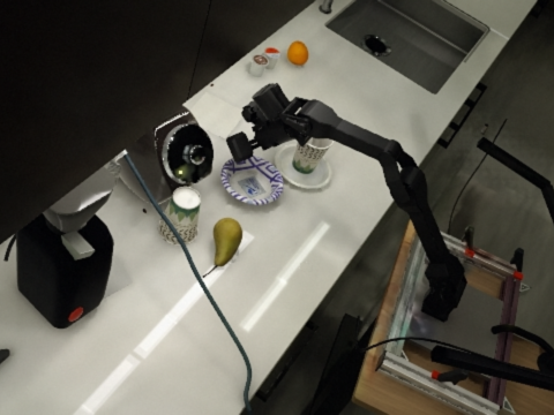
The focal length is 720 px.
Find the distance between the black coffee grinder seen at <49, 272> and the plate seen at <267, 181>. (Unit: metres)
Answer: 0.64 metres
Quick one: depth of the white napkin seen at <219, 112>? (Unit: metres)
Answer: 1.86 metres
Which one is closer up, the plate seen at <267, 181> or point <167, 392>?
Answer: point <167, 392>
